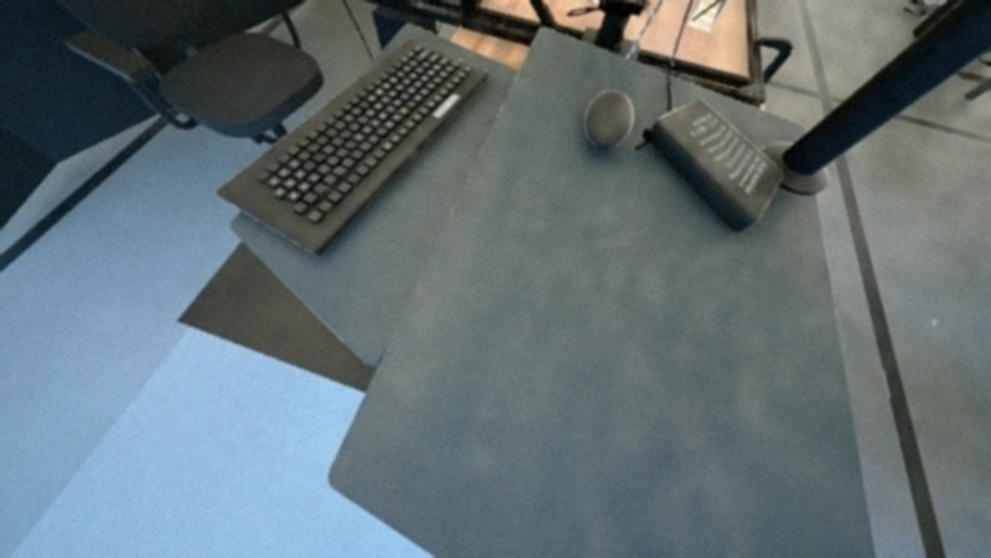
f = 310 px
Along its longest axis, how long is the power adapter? 17.0 cm
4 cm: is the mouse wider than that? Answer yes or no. yes
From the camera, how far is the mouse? 39.9 cm
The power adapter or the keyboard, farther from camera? the keyboard
